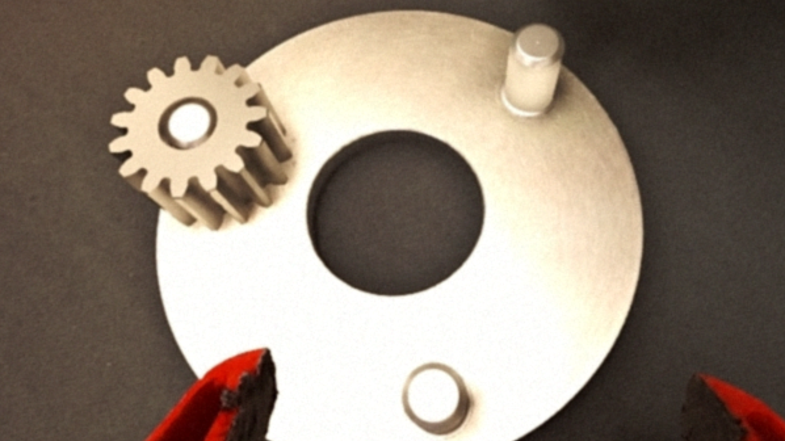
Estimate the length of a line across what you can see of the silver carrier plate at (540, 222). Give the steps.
Actual span ≈ 13.6 cm
Edge pixels: (156, 241), (642, 241)
Span in pixels = 642 - 156 = 486 px
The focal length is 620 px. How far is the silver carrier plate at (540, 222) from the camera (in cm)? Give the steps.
Distance from the camera = focal length × actual span / span in pixels = 620 × 13.6 / 486 = 17.3 cm
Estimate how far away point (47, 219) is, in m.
0.191
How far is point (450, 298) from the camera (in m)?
0.165
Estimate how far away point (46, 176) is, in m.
0.197
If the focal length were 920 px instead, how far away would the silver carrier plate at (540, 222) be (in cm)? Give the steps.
Distance from the camera = focal length × actual span / span in pixels = 920 × 13.6 / 486 = 25.7 cm
